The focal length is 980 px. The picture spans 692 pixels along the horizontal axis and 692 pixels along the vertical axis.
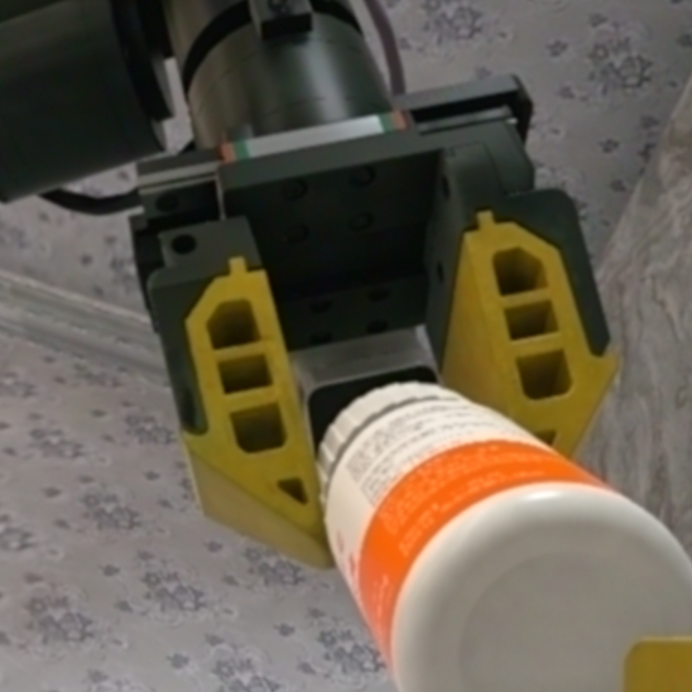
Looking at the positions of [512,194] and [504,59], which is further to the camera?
[504,59]

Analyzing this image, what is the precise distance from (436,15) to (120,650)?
0.51 meters

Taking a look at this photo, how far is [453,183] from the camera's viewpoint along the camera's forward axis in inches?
8.71

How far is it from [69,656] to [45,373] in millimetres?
314

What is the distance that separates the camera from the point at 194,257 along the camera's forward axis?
0.699 ft

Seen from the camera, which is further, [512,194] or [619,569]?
[512,194]

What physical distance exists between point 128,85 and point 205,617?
467 millimetres

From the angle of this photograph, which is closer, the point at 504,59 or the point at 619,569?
the point at 619,569

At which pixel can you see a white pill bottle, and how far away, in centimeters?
(467,515), 13.4 centimeters

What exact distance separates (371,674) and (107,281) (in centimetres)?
41.7

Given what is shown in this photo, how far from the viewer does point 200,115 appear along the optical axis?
0.27 metres

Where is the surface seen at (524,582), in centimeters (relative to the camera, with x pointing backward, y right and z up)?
(-13.4, 2.3, -3.1)

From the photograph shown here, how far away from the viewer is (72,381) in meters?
0.85

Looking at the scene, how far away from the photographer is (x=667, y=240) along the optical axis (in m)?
0.63

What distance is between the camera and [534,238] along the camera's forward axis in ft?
0.72

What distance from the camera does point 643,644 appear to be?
9.1 centimetres

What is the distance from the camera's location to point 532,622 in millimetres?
135

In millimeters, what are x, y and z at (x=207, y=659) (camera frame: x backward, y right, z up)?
(-635, -91, -204)
